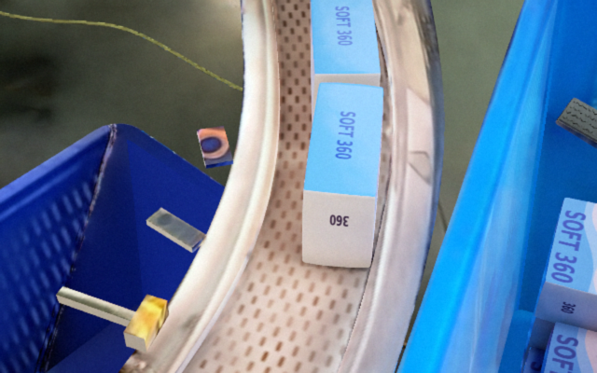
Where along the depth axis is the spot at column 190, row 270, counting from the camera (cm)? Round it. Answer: 85 cm
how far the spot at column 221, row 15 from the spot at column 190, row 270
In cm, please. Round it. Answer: 162 cm
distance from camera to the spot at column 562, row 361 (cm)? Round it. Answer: 103 cm
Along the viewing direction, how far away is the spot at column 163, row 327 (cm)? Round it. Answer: 81 cm
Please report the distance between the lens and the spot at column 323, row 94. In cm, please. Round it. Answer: 87 cm
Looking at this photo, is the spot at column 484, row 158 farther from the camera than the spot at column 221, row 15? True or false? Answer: false
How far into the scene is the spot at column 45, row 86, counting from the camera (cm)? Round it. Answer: 223 cm
